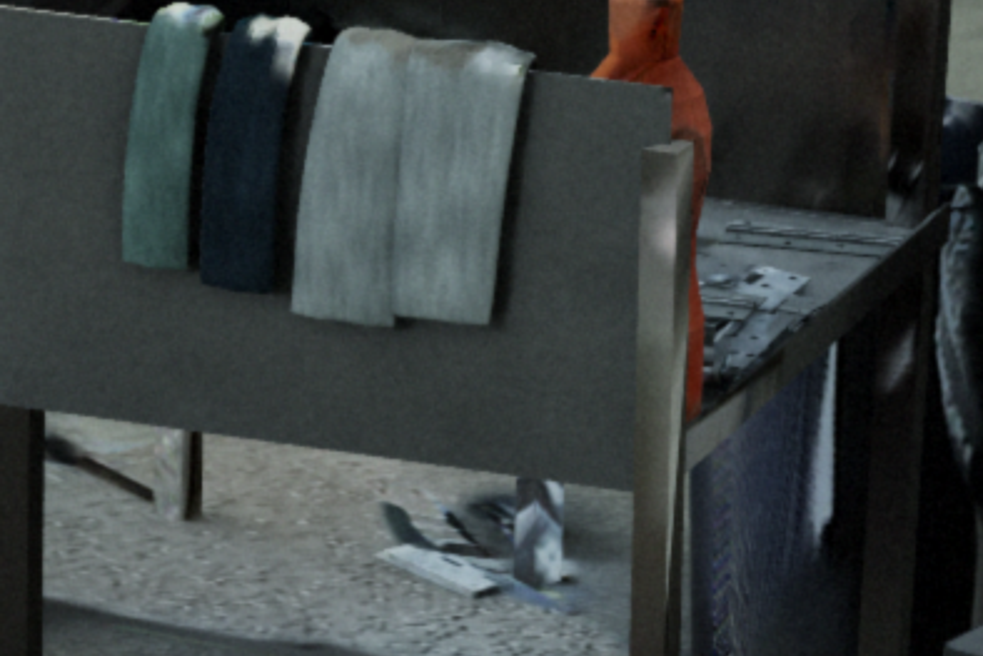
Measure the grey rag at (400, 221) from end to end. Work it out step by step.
Actual size ≈ 18.0 cm
Edges: (382, 326), (433, 40)
Size in the image = √((433 − 382)² + (326 − 40)²) = 291 px
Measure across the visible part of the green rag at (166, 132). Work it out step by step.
Actual size ≈ 16.5 cm
Edges: (146, 266), (187, 5)
Size in the image = √((187 − 146)² + (266 − 5)²) = 264 px
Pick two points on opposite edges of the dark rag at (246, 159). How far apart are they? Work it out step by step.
Actual size ≈ 17.1 cm
Edges: (228, 289), (268, 15)
Size in the image = √((268 − 228)² + (289 − 15)²) = 277 px
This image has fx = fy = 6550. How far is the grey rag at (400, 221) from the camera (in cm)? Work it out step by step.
Depth = focal length × actual size / size in the image = 6550 × 18.0 / 291 = 405.2 cm
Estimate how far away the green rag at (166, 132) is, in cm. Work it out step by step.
Depth = focal length × actual size / size in the image = 6550 × 16.5 / 264 = 409.4 cm
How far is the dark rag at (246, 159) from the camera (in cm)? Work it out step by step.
Depth = focal length × actual size / size in the image = 6550 × 17.1 / 277 = 404.4 cm
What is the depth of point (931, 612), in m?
4.88
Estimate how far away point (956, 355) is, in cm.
482.2
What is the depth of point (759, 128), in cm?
454.3
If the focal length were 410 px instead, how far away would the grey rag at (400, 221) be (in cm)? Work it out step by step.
Depth = focal length × actual size / size in the image = 410 × 18.0 / 291 = 25.4 cm
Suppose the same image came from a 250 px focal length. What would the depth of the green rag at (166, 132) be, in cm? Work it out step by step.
Depth = focal length × actual size / size in the image = 250 × 16.5 / 264 = 15.6 cm
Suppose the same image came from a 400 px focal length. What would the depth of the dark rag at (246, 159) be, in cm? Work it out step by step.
Depth = focal length × actual size / size in the image = 400 × 17.1 / 277 = 24.7 cm
